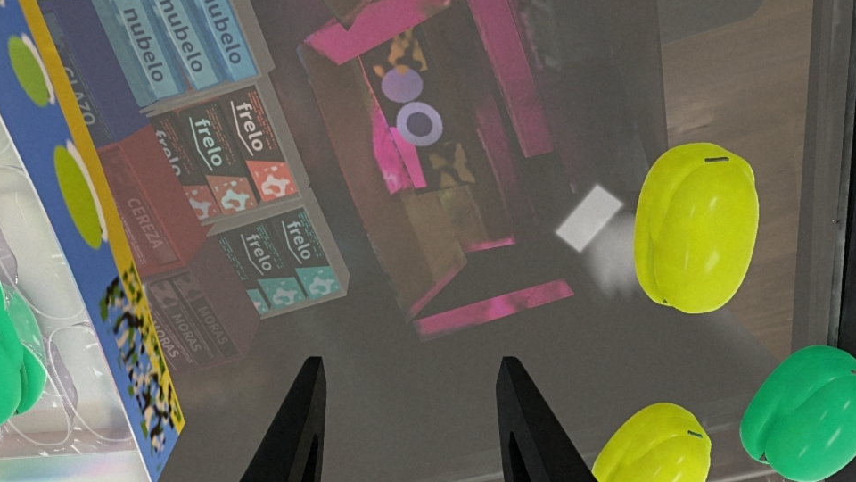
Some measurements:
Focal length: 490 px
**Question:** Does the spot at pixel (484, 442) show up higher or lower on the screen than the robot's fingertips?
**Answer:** lower

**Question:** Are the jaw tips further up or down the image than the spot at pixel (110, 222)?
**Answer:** down

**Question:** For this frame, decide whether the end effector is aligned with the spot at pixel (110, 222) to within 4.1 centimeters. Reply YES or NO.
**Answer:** NO

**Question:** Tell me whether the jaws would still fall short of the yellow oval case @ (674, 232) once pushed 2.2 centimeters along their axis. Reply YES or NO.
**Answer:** YES

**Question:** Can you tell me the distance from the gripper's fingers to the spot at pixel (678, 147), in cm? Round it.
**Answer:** 11

